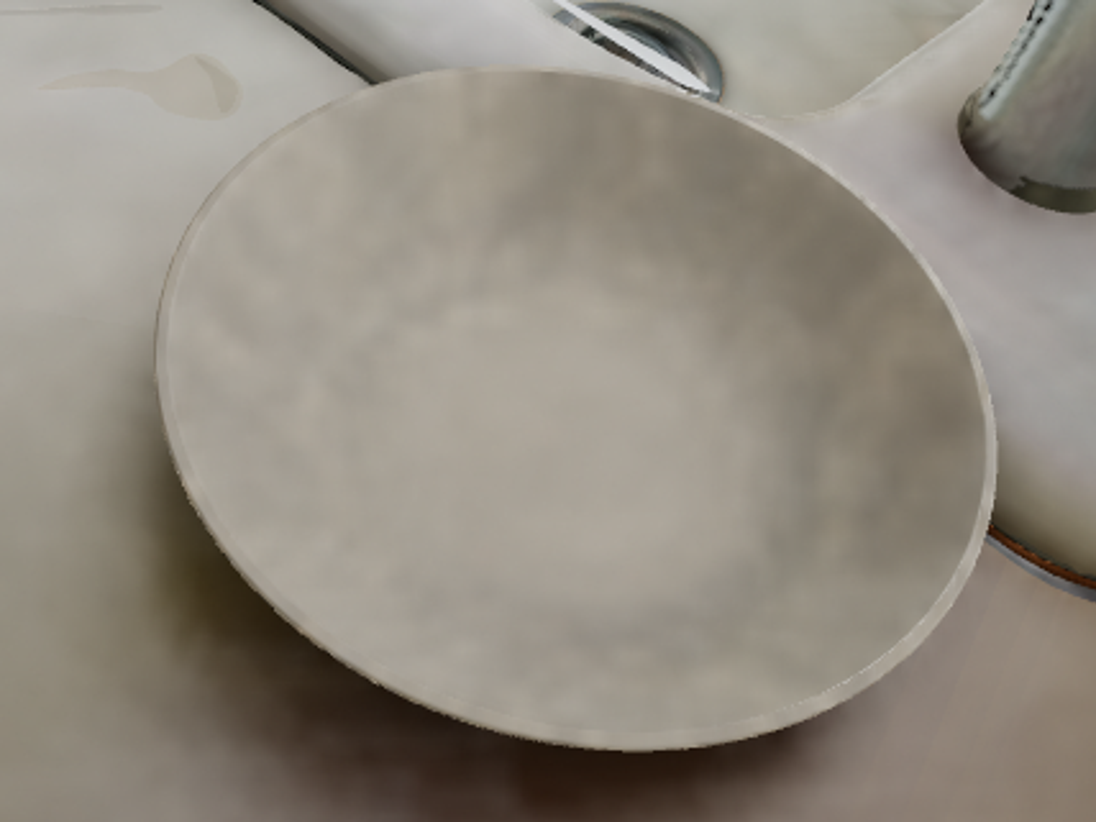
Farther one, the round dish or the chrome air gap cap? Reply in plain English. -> The chrome air gap cap lies farther out.
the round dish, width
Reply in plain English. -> Approximately 13.4 cm.
